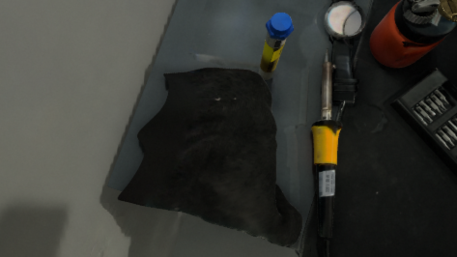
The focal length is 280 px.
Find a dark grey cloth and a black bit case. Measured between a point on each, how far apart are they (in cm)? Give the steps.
Dark grey cloth: pixel (214, 112), depth ~ 28.9 cm
Black bit case: pixel (440, 113), depth ~ 31.3 cm
Difference in the image plane ~ 25.0 cm
Depth difference = 31.3 - 28.9 = 2.4 cm
Straight-line distance = sqrt(difference in the image plane**2 + depth difference**2) = sqrt(25.0**2 + 2.4**2) = 25.1 cm
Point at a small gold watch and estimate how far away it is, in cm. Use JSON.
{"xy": [449, 8], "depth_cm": 26.8}
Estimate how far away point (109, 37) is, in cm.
25.1
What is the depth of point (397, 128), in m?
0.32
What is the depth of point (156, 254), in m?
0.76
